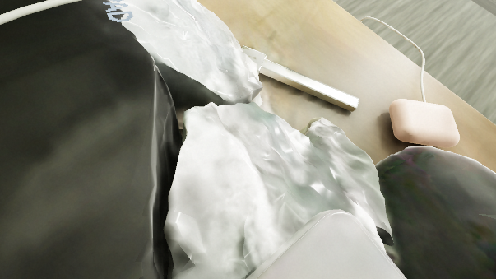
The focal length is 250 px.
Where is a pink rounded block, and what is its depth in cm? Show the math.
Position in the image: (437, 132)
Endpoints: (421, 144), (427, 102)
Apparent span = sqrt((427 - 421)**2 + (144 - 102)**2) = 42 px
Real span ~ 4.3 cm
Depth = focal length * real span / apparent span = 250 * 4.3 / 42 = 25.6 cm
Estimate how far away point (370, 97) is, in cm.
27.4
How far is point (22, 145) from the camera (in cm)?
9.3
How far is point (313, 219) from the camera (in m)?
0.097
